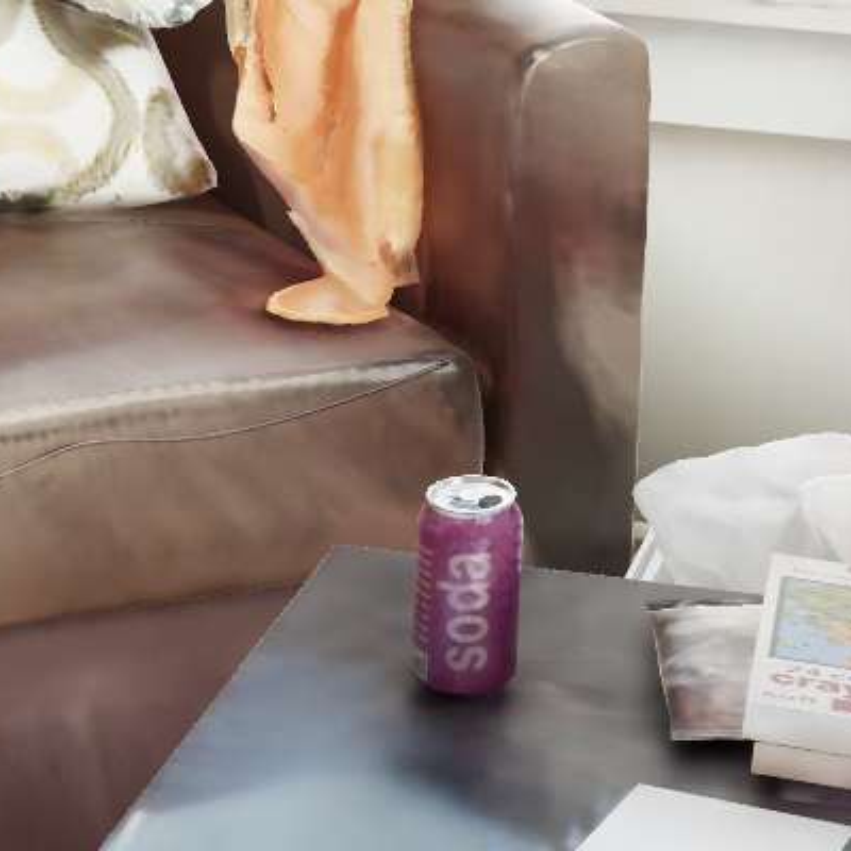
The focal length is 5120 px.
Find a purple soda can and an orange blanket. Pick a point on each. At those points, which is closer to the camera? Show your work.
Purple soda can: at (471, 537), depth: about 294.8 cm
Orange blanket: at (354, 194), depth: about 356.7 cm
Depths: 294.8 < 356.7
Closer: purple soda can
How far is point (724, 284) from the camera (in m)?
4.257
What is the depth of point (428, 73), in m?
3.550
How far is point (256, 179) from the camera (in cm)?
378.3
